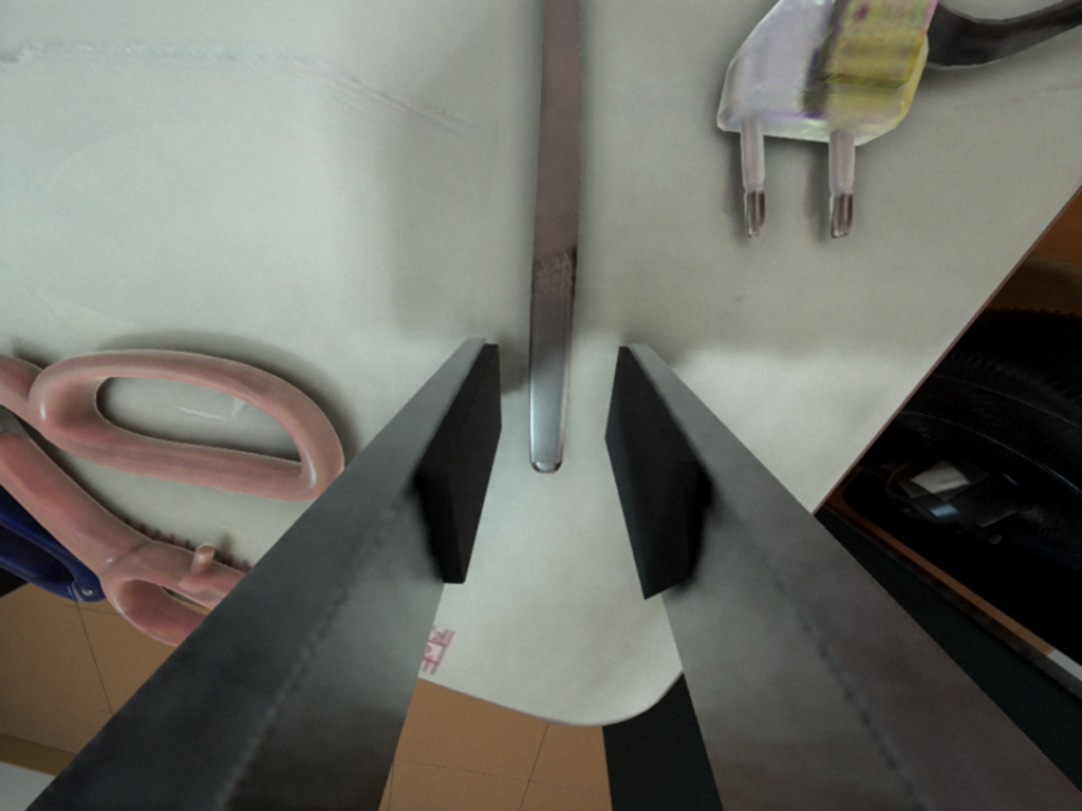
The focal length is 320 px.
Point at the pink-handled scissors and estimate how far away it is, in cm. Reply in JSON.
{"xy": [32, 394], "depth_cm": 8.3}
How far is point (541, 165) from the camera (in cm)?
7.0
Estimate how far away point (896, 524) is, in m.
0.782
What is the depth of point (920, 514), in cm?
47.8
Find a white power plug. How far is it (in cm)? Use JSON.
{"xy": [771, 83], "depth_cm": 5.9}
